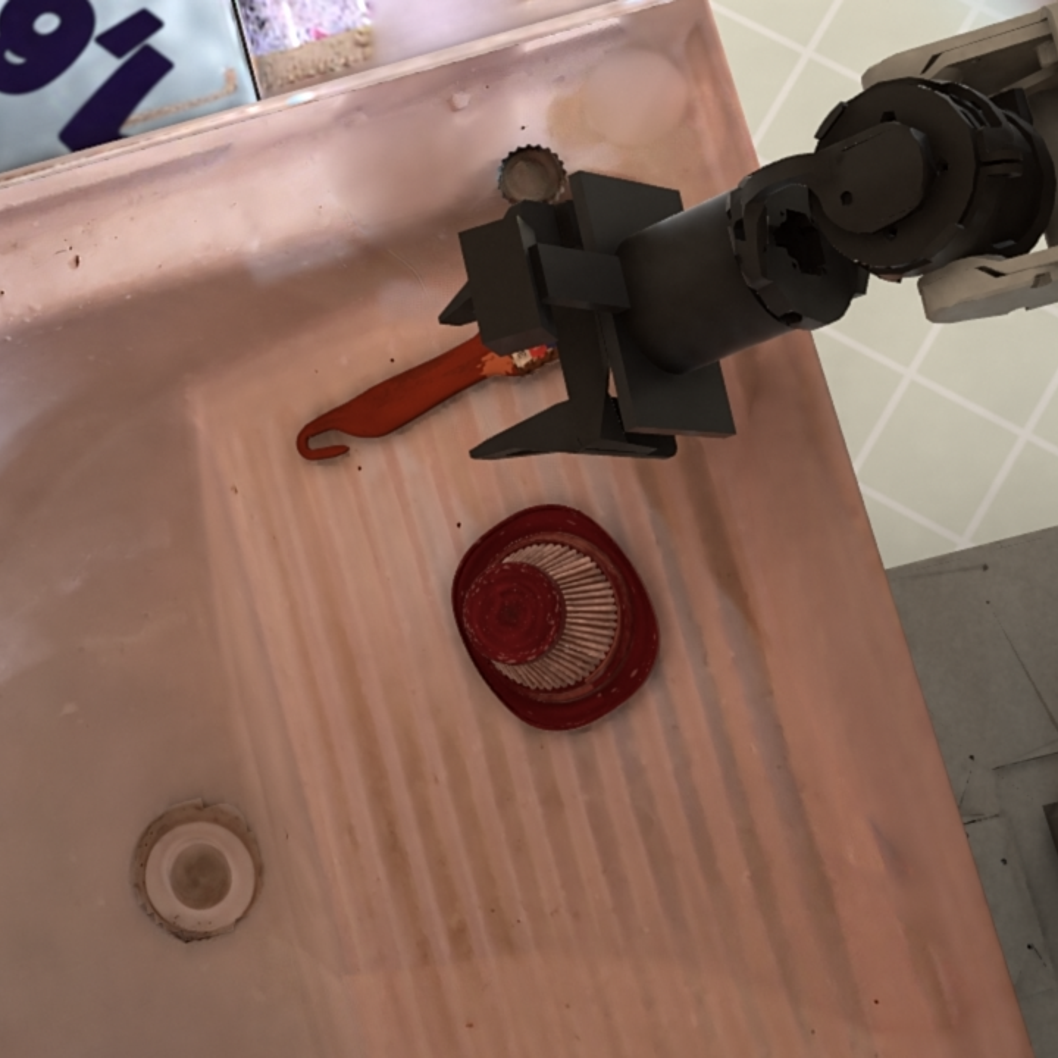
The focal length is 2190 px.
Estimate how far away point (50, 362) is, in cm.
110.8
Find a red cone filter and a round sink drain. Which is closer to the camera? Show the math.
Red cone filter: pixel (562, 661), depth ~ 100.9 cm
Round sink drain: pixel (194, 863), depth ~ 126.3 cm
Depths: 100.9 < 126.3
Answer: red cone filter
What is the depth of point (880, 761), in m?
0.974
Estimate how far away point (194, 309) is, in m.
1.092
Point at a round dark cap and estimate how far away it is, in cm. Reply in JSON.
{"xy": [529, 181], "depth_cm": 103.8}
